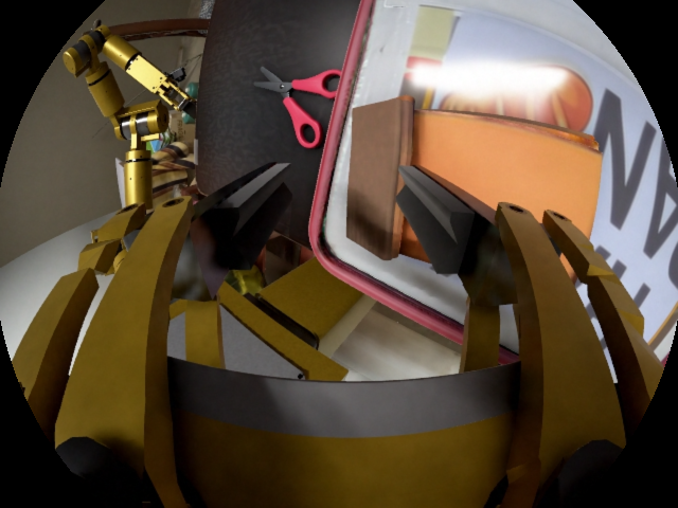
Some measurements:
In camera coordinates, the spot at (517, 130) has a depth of 0.098 meters.
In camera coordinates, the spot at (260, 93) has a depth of 0.227 meters.
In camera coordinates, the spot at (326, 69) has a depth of 0.178 meters.
